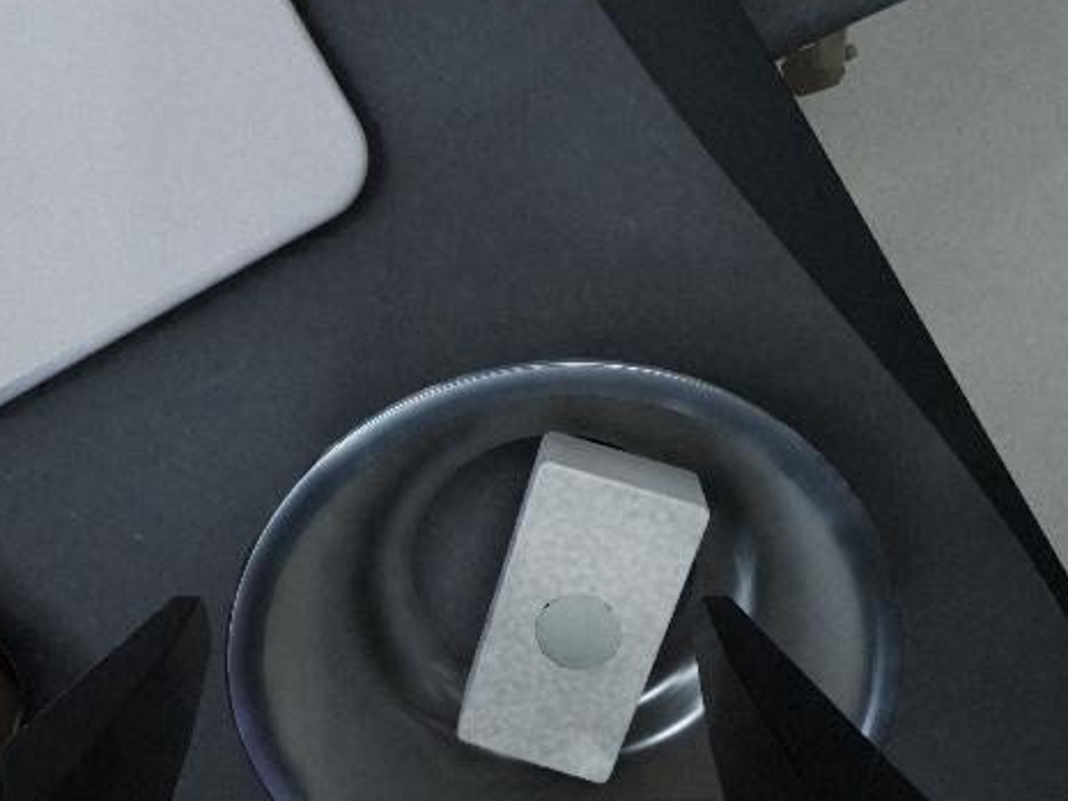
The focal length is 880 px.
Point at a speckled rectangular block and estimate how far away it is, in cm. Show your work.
Location: (584, 600)
Endpoints: (537, 763), (633, 454)
Apparent size = sqrt((633 - 537)^2 + (763 - 454)^2) = 324 px
Physical size ≈ 7.3 cm
Depth = focal length * physical size / apparent size = 880 * 7.3 / 324 = 19.8 cm
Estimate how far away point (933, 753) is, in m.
0.23
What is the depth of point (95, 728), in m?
0.10
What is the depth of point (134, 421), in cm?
20.4
